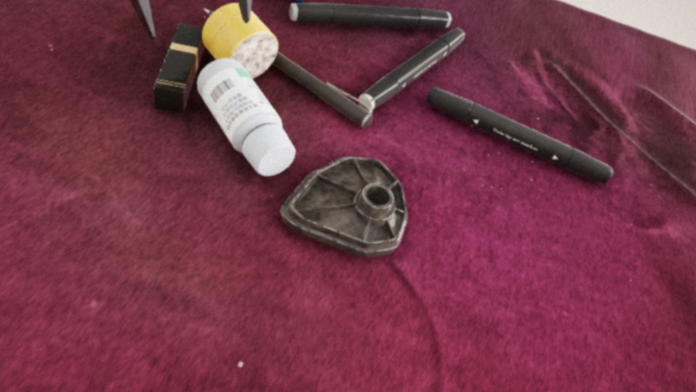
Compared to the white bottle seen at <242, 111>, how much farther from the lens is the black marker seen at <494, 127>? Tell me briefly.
By about 78 mm.
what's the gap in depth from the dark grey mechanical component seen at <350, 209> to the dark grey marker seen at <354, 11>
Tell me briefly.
Roughly 135 mm.
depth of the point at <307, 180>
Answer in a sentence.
I'd estimate 333 mm.
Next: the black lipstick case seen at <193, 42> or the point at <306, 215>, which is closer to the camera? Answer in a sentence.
The nearer one is the point at <306, 215>.
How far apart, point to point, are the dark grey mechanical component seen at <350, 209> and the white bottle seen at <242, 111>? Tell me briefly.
85 mm
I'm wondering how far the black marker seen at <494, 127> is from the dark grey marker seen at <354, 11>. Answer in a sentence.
It's about 151 mm.
